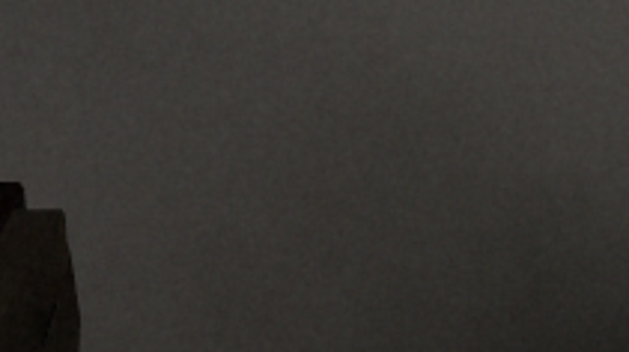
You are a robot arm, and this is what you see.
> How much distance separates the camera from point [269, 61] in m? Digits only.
0.146
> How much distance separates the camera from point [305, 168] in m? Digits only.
0.149
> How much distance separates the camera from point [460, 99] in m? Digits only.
0.151
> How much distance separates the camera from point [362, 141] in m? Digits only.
0.150
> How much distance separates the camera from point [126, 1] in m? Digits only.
0.143
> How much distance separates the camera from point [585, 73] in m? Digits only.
0.153
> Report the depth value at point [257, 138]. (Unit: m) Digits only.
0.148
